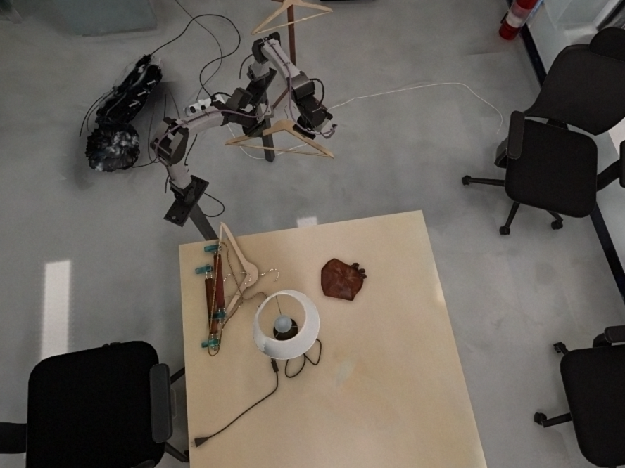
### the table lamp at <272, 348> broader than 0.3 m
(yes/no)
No.

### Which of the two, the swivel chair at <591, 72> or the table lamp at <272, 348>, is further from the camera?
The swivel chair.

